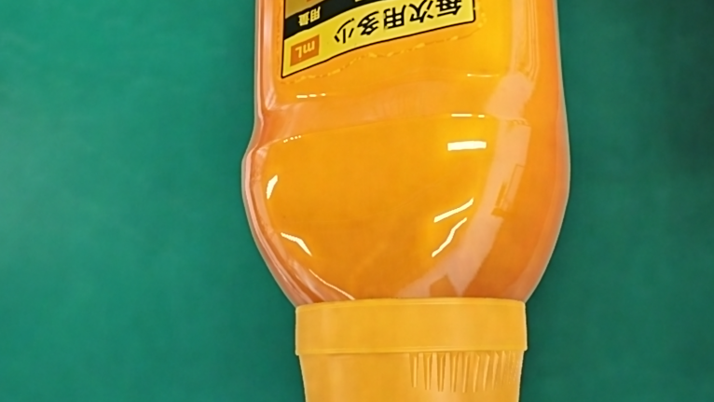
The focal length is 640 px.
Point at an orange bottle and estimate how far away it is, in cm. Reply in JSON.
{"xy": [441, 242], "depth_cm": 12.9}
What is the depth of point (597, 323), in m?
0.177
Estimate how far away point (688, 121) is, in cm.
18.4
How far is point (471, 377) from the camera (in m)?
0.133
